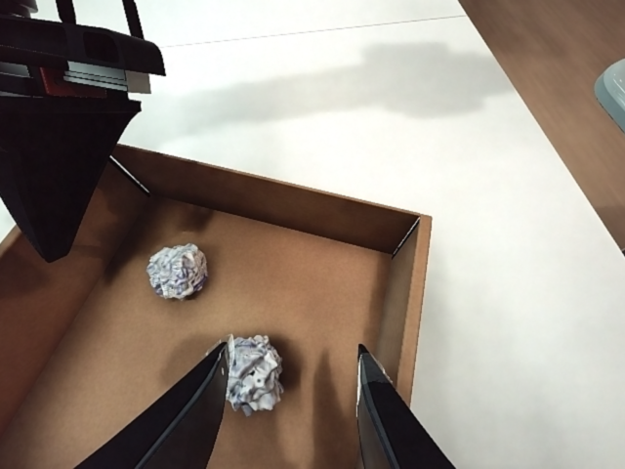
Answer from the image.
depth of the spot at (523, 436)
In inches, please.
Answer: 5.7
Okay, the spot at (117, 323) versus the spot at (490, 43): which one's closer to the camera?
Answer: spot at (117, 323)
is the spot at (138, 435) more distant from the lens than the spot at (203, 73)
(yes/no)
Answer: No
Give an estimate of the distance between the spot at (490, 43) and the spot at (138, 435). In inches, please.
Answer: 80.3
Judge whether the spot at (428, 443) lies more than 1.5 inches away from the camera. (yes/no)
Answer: Yes
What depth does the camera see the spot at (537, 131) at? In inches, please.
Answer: 9.2
